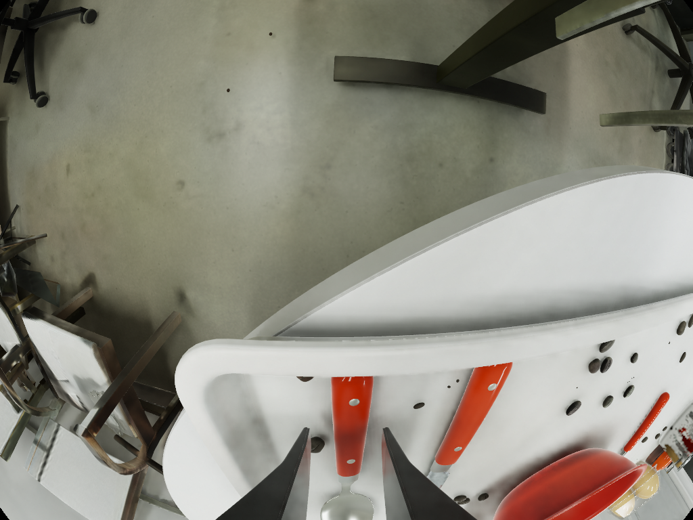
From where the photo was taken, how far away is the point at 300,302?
134 mm

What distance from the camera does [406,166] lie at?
777 mm

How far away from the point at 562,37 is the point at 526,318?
197 millimetres

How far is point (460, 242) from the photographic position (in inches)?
4.17

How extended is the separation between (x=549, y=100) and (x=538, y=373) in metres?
0.956

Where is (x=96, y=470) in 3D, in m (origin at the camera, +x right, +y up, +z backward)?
(-0.855, -0.721, -0.549)

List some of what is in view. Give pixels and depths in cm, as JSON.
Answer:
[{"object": "red handled spoon", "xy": [354, 403], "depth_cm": 11.2}, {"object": "red handled knife", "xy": [488, 384], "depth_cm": 11.1}, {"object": "red bowl", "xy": [537, 498], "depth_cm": 12.8}]

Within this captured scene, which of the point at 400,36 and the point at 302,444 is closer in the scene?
the point at 302,444

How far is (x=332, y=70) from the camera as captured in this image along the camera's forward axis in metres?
0.684

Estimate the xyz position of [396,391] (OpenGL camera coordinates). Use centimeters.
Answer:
(2.3, -6.1, -12.5)

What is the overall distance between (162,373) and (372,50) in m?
1.485

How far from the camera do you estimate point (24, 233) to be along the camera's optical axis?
0.855m

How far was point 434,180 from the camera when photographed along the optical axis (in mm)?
788

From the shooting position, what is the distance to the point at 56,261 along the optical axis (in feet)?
2.969

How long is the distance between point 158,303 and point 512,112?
1382 millimetres

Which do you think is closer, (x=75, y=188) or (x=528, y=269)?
(x=528, y=269)

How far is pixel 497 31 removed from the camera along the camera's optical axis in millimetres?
303

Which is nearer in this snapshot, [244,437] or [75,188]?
[244,437]
